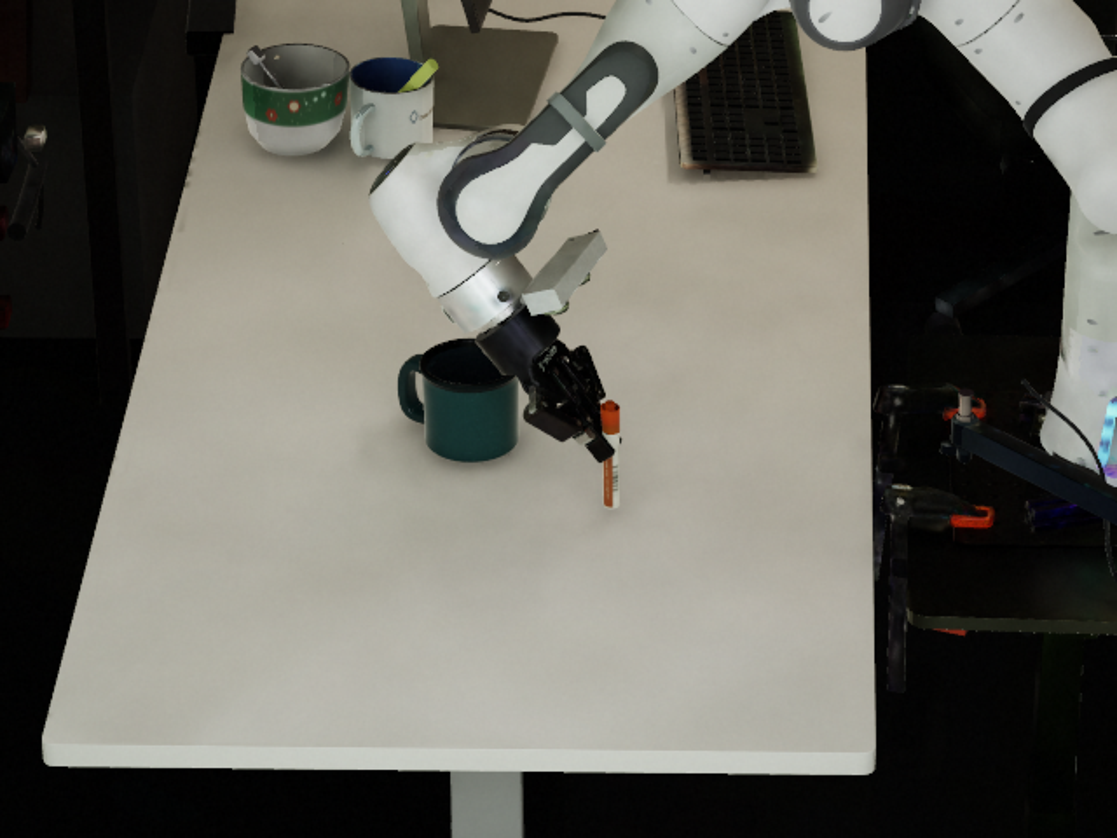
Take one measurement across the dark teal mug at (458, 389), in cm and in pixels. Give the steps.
True size: about 13.3 cm
Endpoints: (458, 338), (458, 460)
Apparent size = 460 - 338 = 122 px
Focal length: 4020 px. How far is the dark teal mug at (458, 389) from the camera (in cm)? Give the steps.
Depth = focal length * true size / apparent size = 4020 * 13.3 / 122 = 438.2 cm
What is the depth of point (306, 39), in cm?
510.7
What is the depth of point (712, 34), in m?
3.833
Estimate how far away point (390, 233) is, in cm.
396.3
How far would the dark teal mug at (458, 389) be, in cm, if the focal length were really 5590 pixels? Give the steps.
Depth = focal length * true size / apparent size = 5590 * 13.3 / 122 = 609.4 cm
